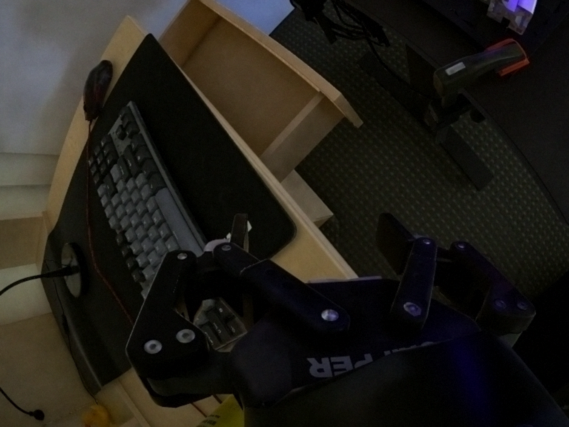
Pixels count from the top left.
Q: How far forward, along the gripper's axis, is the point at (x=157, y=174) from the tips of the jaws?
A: 16.0 cm.
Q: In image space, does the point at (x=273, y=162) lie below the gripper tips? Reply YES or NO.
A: NO.
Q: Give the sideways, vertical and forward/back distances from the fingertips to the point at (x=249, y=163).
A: 4.4 cm to the left, then 0.8 cm up, then 12.4 cm forward.
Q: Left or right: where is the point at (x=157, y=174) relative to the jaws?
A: Left.
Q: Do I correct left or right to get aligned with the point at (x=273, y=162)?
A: Left.
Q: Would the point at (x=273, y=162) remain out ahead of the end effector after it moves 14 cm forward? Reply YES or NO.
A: YES.
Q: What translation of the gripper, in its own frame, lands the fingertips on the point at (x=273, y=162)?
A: 1.6 cm to the left, then 1.3 cm down, then 21.4 cm forward.
